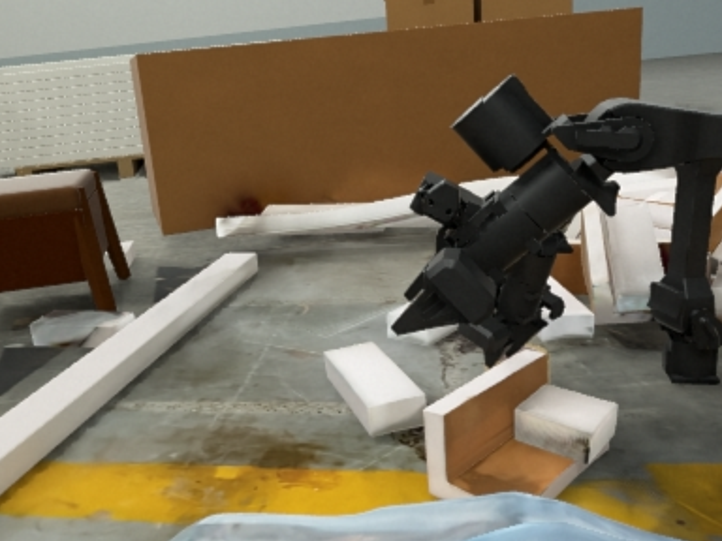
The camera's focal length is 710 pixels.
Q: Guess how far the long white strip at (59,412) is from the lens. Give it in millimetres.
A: 1031
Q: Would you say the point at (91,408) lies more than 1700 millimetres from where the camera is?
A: no
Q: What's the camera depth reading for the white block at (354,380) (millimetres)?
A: 1074
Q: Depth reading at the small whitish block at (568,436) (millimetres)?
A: 874
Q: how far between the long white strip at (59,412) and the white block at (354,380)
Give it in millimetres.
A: 449
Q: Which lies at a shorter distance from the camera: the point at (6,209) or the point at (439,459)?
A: point at (439,459)
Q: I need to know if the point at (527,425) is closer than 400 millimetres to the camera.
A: no
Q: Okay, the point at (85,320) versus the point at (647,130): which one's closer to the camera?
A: point at (647,130)
